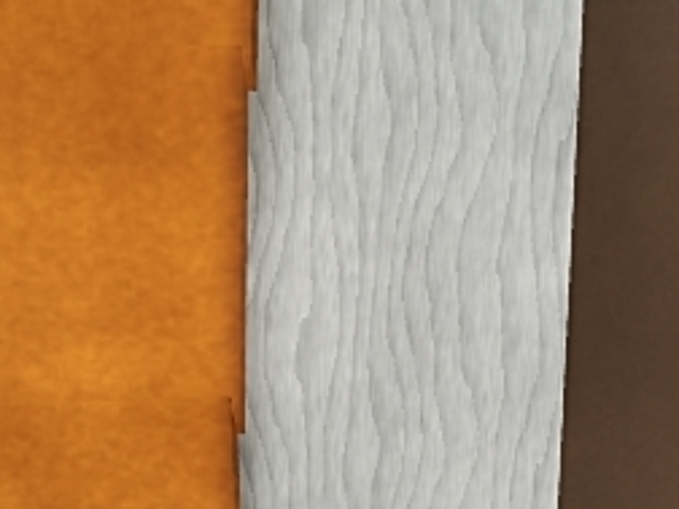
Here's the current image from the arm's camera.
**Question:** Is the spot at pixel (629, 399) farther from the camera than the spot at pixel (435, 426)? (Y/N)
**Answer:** Y.

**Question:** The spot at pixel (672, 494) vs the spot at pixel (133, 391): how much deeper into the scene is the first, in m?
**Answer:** Approx. 0.127 meters.

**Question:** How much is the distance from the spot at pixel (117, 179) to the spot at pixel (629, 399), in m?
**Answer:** Approx. 0.192 meters.

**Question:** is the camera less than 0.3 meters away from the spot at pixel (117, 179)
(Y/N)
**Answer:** Y.

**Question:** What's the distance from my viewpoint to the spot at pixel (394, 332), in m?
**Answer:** Approx. 0.176 meters.

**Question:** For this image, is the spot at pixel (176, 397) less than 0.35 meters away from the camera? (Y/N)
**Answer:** Y.

